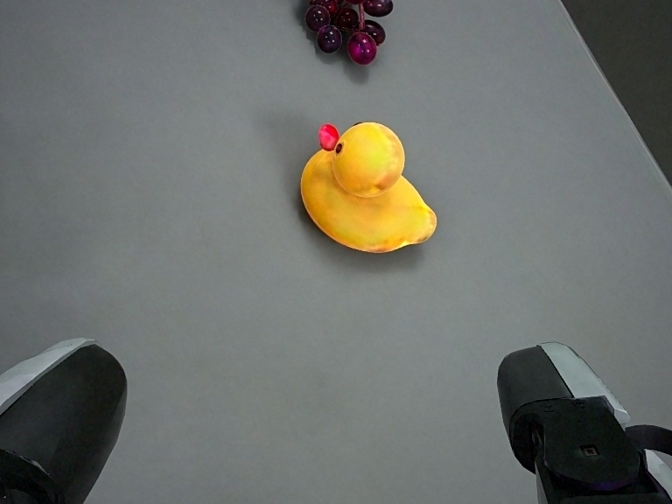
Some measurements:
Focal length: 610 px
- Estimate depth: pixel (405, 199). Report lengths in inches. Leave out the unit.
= 14.1
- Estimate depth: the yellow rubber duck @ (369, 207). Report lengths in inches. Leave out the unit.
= 13.7
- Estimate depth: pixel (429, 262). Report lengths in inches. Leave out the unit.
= 15.4
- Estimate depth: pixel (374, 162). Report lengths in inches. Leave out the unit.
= 12.4
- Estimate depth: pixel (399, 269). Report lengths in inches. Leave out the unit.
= 15.0
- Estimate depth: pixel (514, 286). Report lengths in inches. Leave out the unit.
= 16.2
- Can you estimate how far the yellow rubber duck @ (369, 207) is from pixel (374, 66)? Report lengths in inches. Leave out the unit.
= 5.2
